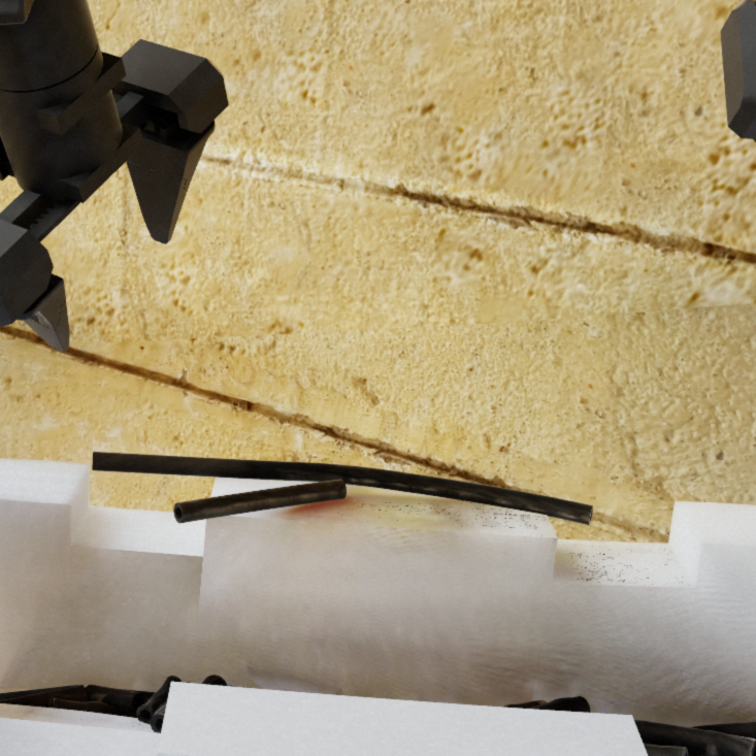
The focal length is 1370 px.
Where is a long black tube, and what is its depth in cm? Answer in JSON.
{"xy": [556, 504], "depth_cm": 79.3}
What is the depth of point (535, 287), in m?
0.980
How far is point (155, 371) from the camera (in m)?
1.226
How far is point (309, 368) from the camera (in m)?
1.120
